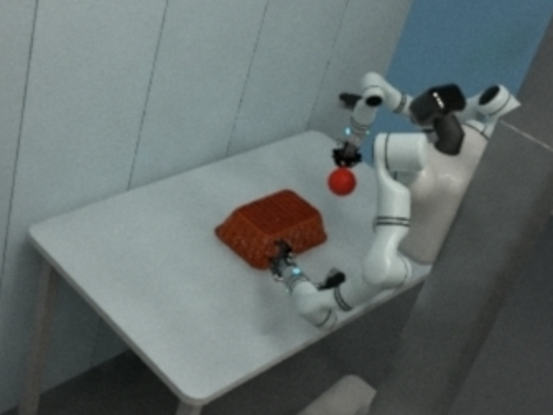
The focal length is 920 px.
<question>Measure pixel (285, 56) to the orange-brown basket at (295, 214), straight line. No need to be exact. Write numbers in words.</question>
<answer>Fifty-five centimetres.</answer>
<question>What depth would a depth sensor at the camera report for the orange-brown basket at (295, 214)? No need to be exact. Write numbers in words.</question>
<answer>Two hundred sixty-one centimetres.</answer>
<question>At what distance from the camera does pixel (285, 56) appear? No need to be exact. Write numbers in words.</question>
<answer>Two hundred eighty-six centimetres.</answer>
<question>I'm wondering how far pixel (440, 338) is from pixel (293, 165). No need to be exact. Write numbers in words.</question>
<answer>Ninety centimetres.</answer>
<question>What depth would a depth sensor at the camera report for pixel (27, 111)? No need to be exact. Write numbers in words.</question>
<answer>Two hundred seventeen centimetres.</answer>
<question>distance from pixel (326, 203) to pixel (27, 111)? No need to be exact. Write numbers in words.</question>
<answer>One hundred five centimetres.</answer>
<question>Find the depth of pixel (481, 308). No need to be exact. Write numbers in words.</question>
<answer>Two hundred nineteen centimetres.</answer>
